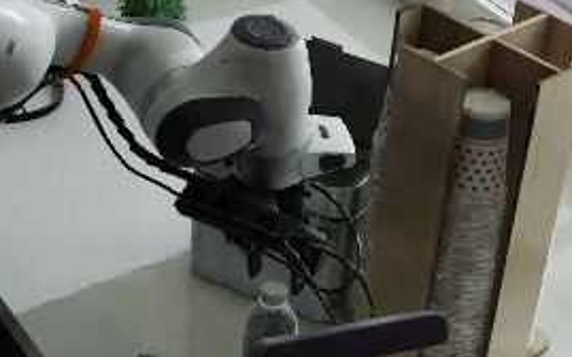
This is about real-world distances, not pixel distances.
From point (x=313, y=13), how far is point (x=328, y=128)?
It comes to 4.0 feet.
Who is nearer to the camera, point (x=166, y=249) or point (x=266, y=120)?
Looks like point (x=266, y=120).
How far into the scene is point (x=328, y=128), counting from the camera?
5.4 feet, roughly.
